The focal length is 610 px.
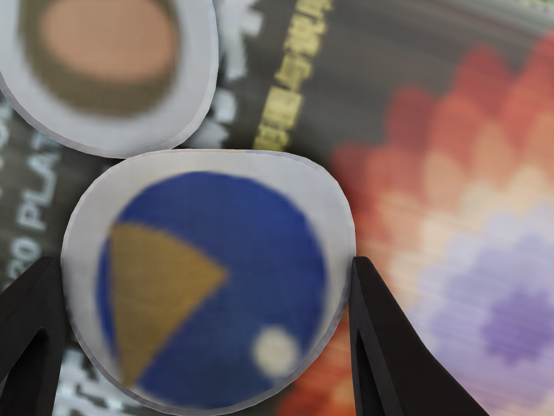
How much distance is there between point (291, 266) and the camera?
0.133 m

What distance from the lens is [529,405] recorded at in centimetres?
17.1

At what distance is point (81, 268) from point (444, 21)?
0.099 meters

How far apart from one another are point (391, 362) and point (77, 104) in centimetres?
9.3

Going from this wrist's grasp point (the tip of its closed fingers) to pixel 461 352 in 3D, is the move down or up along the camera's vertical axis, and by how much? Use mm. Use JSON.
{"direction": "down", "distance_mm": 25}

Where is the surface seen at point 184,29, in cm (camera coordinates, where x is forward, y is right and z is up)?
(13.8, -2.1, 4.0)

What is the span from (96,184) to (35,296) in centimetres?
2.5

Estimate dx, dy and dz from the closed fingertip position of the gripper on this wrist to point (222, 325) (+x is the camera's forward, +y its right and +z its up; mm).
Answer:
(2, 3, -12)

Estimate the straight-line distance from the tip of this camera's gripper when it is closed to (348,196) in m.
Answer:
0.041

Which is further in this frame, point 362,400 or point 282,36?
point 282,36

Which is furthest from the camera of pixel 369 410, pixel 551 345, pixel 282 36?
pixel 551 345

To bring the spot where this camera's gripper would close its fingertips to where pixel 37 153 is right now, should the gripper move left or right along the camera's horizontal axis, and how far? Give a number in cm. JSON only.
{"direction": "left", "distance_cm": 4.3}

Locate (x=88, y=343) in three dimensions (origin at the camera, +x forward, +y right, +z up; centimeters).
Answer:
(13.8, -4.2, -3.0)

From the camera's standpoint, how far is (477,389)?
0.557ft

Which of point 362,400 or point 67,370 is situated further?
point 67,370

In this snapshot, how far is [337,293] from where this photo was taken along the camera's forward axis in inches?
5.30

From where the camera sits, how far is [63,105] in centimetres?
14.3

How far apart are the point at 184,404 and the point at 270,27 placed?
89 mm

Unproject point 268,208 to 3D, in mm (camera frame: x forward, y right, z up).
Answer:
(130, -2, 0)

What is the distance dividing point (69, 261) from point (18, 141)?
1.43 inches

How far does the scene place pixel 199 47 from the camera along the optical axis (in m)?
0.140

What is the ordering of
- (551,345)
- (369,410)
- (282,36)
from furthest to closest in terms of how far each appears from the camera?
(551,345) → (282,36) → (369,410)

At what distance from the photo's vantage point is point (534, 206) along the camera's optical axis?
15.4 centimetres

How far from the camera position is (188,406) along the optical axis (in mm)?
142

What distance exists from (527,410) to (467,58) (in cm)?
9.9

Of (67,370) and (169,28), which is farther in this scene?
(67,370)

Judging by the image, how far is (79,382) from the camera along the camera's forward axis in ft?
0.558
